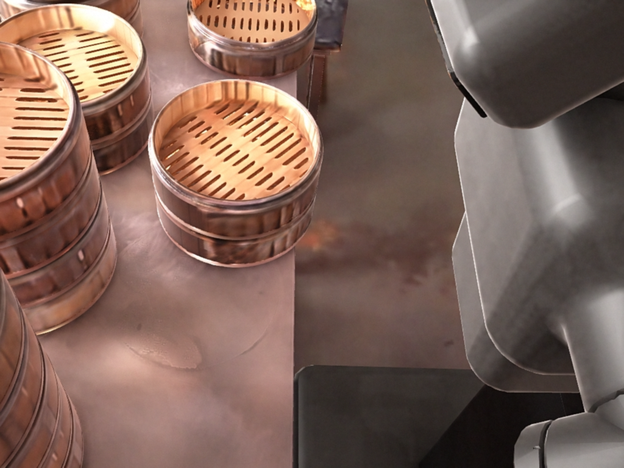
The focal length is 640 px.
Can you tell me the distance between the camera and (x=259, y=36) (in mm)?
1043

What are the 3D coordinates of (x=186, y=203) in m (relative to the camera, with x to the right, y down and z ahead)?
(-0.144, -0.035, 0.732)

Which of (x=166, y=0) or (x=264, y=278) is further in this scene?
(x=166, y=0)

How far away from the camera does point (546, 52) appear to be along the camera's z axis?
29.5 cm

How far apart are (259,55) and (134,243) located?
1.184ft

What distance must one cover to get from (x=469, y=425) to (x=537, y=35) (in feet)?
2.762

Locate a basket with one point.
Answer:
[218,104]

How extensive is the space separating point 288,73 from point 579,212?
2.516 feet

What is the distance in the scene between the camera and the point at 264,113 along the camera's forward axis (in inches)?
33.65

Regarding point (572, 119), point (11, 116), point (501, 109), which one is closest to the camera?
point (501, 109)

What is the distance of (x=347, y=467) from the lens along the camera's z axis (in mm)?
1289

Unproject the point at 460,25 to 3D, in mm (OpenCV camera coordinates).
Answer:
(73, -102, 313)

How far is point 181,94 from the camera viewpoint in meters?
0.805

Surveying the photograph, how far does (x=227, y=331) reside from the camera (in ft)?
2.517

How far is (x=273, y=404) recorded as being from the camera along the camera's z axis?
0.721 m

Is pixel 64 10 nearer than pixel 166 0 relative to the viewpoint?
Yes

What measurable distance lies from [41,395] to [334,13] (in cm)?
157.9

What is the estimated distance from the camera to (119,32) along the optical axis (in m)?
0.898
